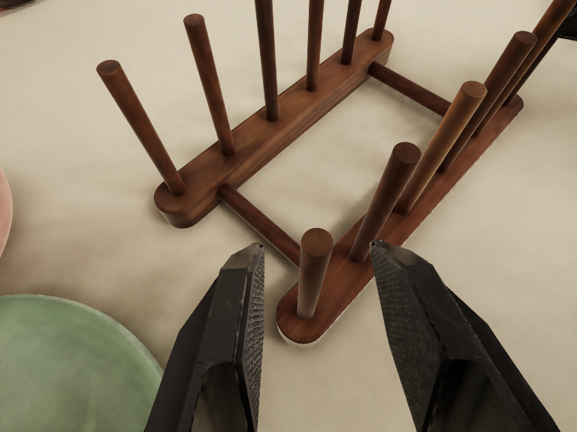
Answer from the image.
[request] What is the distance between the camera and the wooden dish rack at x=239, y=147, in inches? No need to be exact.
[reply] 8
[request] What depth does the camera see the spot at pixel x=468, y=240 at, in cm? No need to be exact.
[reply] 18
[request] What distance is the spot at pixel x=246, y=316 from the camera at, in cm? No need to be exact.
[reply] 6
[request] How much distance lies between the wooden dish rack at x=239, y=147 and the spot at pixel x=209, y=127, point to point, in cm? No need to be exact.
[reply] 5
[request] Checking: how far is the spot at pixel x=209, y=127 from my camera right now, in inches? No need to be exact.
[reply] 9
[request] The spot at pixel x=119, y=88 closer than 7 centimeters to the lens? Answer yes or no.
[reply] no
